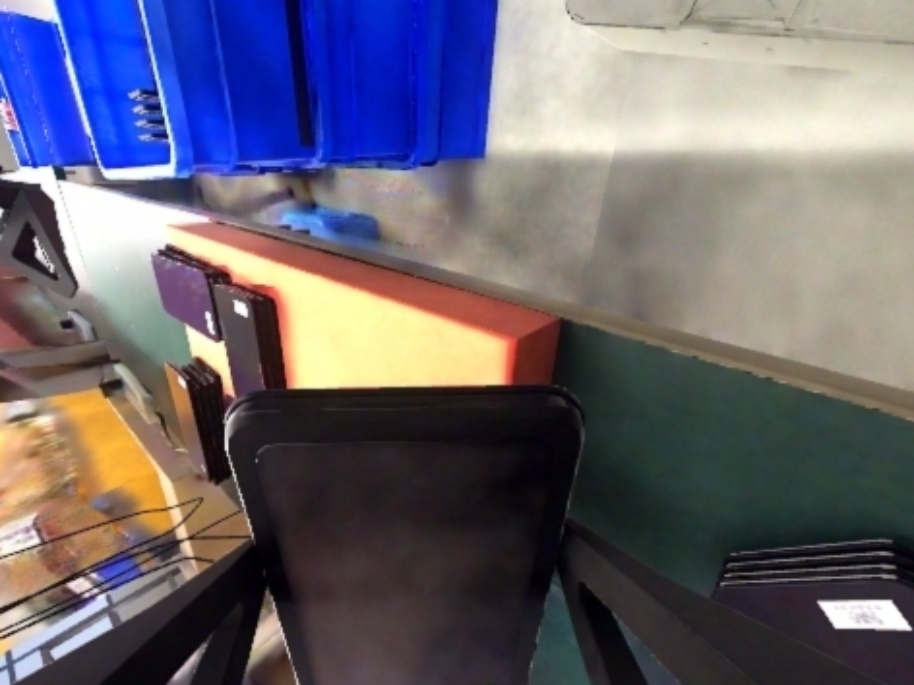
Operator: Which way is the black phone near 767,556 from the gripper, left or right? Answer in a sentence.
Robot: To center on the black phone near 767,556, the arm must translate right.
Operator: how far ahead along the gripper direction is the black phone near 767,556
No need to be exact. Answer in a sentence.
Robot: The forward distance from the fingertips along the gripper's pointing direction to the black phone near 767,556 is 7 centimeters.
